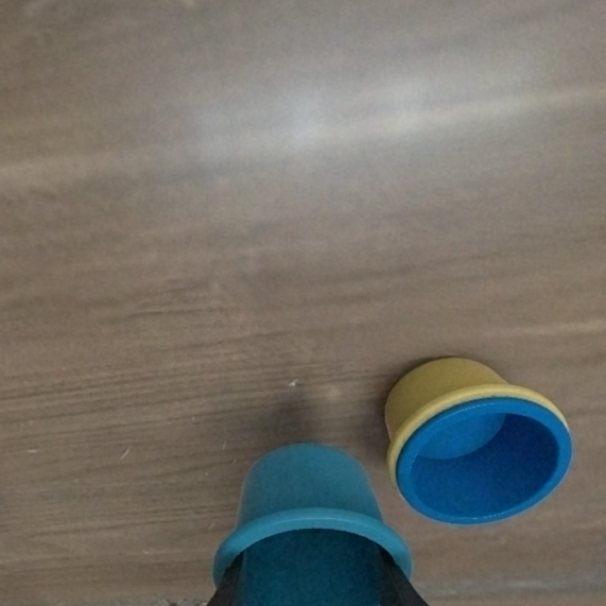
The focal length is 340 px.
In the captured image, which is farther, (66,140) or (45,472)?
(45,472)

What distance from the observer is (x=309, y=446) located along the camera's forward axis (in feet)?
0.48

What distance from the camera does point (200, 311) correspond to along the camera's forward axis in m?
0.18

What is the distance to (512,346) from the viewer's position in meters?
0.20

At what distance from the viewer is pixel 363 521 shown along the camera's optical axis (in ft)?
0.37

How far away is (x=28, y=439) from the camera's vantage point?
0.693 feet

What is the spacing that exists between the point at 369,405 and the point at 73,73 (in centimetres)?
21.7

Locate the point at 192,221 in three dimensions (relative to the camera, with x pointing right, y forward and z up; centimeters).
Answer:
(-5.4, 16.9, 3.8)

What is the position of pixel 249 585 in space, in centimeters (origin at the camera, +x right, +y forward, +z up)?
(-2.3, 13.5, -12.2)

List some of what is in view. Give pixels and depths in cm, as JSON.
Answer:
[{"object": "light blue cup", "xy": [303, 571], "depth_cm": 15.2}]

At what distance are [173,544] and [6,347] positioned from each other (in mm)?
192

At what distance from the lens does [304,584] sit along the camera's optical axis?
0.484ft

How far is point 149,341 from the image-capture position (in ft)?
0.62

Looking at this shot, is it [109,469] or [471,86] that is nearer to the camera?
[471,86]

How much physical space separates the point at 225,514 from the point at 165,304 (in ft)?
0.56

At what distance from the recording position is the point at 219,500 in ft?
0.77

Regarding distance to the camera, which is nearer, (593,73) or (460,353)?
(593,73)

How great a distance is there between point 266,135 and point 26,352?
0.18 metres
